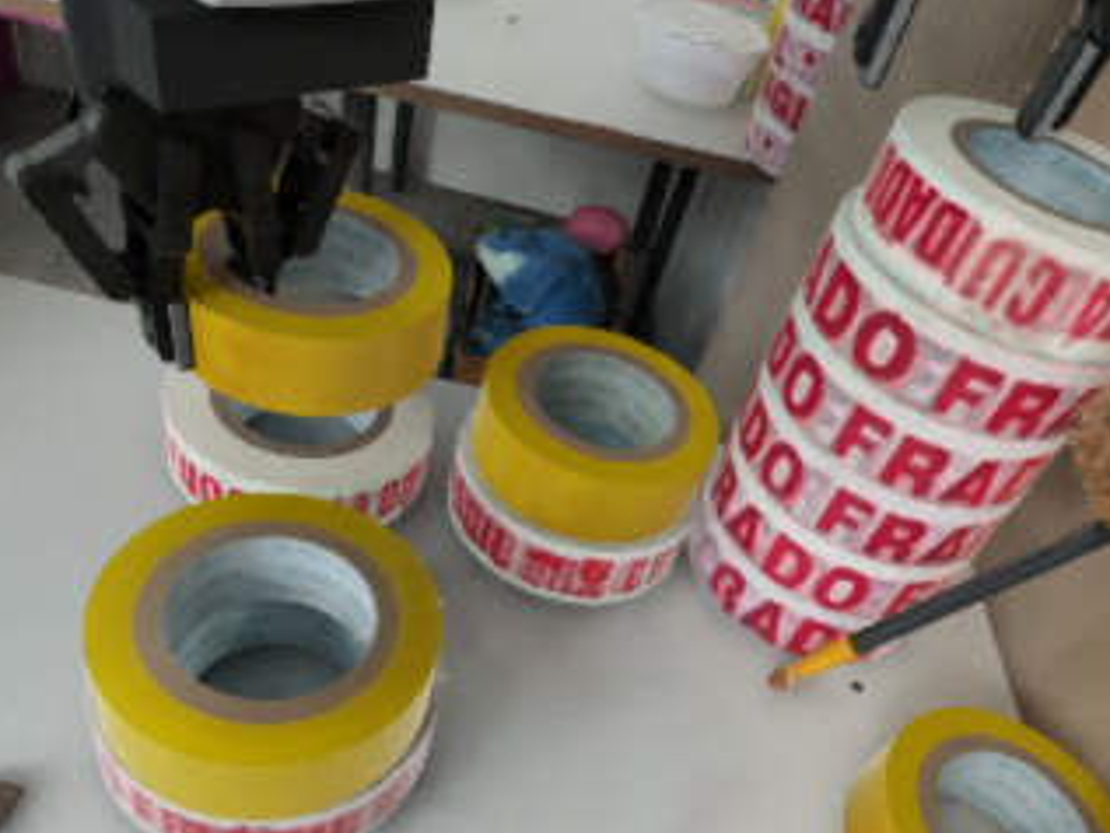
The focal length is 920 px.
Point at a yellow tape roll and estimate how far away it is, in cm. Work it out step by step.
Position in the image: (316, 733)
Endpoints: (84, 658), (436, 658)
Size in pixels = 436 - 84 = 352 px
Actual size ≈ 12.2 cm
Distance = focal length · actual size / size in pixels = 920 · 12.2 / 352 = 31.9 cm
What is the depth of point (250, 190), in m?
0.358
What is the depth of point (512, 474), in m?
0.461
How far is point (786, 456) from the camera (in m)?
0.451
